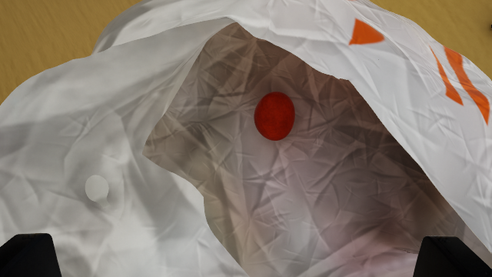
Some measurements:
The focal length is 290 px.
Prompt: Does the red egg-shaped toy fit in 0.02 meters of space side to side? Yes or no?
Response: No.

